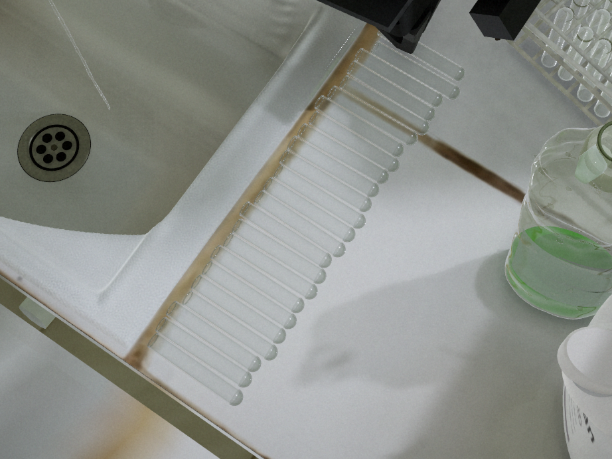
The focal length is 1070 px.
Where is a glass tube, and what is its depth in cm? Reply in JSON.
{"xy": [235, 398], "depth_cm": 68.3}
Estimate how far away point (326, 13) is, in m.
0.803
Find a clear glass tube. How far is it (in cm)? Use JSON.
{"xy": [431, 60], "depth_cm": 77.7}
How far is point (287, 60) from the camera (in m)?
0.788
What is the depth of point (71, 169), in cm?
101.9
